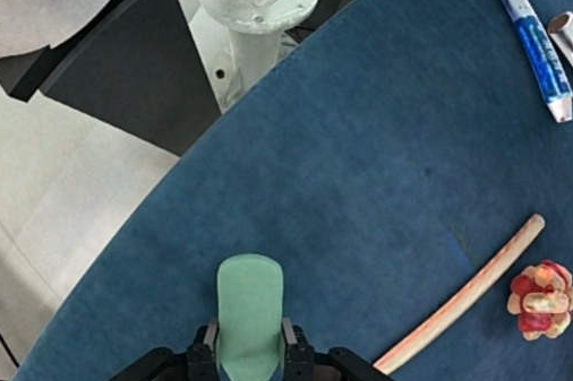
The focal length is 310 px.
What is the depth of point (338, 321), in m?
0.217
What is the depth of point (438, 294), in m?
0.214
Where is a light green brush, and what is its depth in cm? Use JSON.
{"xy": [254, 321], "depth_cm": 17.1}
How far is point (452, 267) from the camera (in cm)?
21.1
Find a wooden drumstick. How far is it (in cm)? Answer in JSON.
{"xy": [391, 358], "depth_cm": 20.8}
